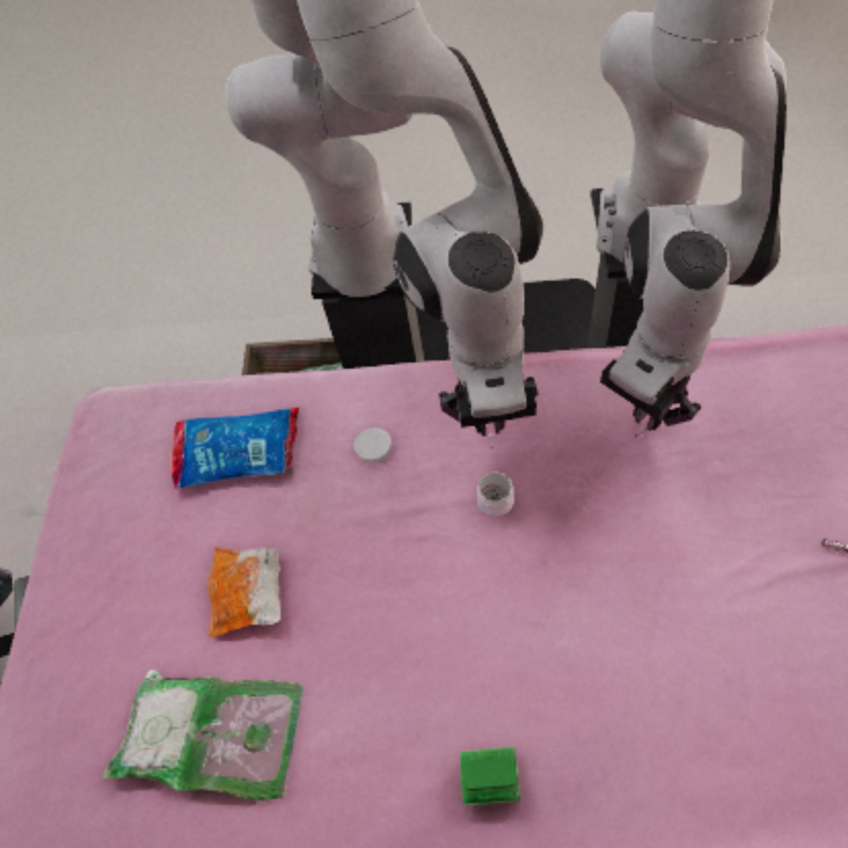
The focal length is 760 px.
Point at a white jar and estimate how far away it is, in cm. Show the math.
Pixel: (500, 482)
Endpoints: (495, 471), (495, 515)
Span in pixels = 515 - 471 = 44 px
Real span: about 6.1 cm
Depth = focal length * real span / span in pixels = 760 * 6.1 / 44 = 105.4 cm
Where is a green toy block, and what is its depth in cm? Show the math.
Pixel: (476, 765)
Endpoints: (461, 778), (517, 773)
Span in pixels = sqrt((517 - 461)^2 + (778 - 773)^2) = 56 px
Real span: about 6.2 cm
Depth = focal length * real span / span in pixels = 760 * 6.2 / 56 = 84.1 cm
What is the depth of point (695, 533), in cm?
103.0
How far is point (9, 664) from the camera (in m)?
0.966
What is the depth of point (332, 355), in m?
1.858
